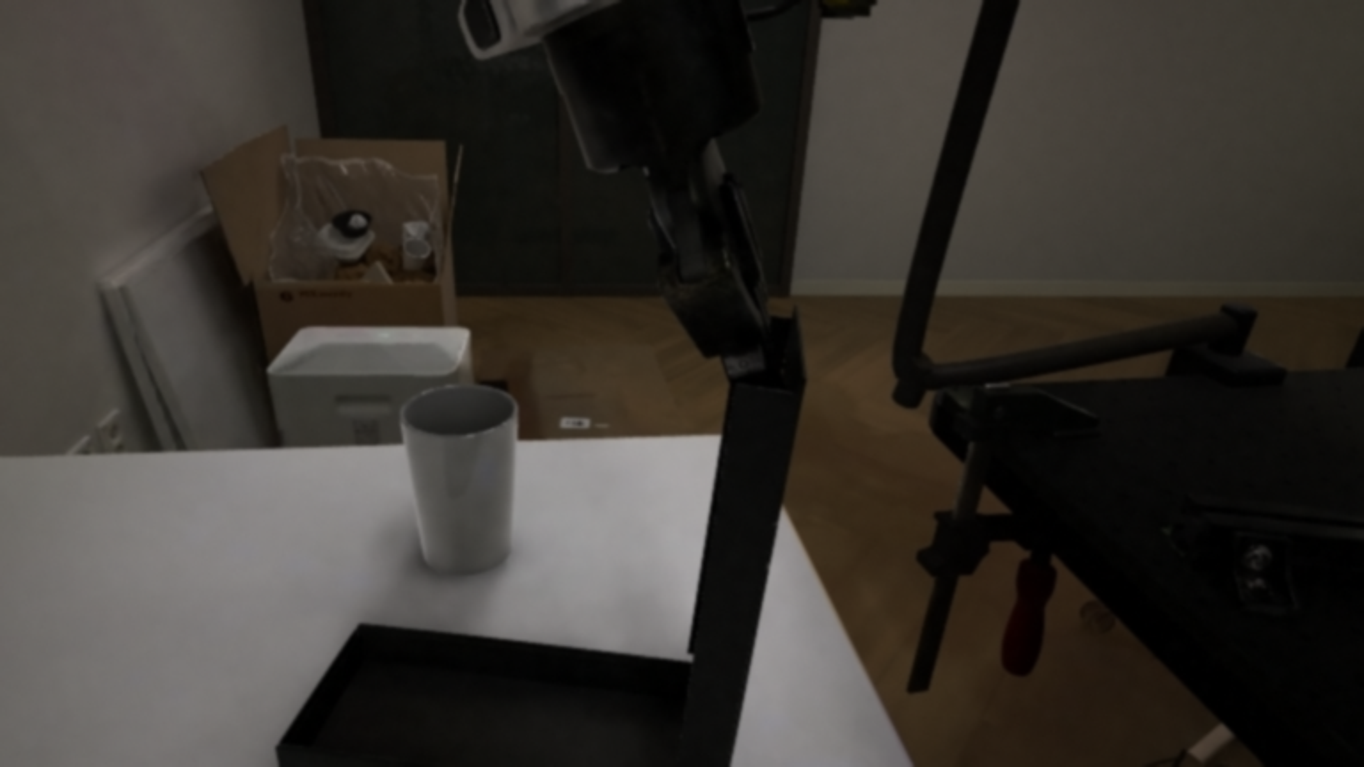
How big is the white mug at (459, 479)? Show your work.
Actual size ≈ 14.5 cm
Endpoints: (459, 385), (459, 574)
Size in pixels = 574 - 385 = 189 px
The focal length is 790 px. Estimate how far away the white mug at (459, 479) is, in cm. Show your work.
Distance = focal length · actual size / size in pixels = 790 · 14.5 / 189 = 60.6 cm
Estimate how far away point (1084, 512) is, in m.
0.460
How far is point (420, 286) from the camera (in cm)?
198.1
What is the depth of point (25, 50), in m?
1.315
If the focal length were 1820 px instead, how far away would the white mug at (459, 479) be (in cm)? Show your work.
Distance = focal length · actual size / size in pixels = 1820 · 14.5 / 189 = 139.6 cm
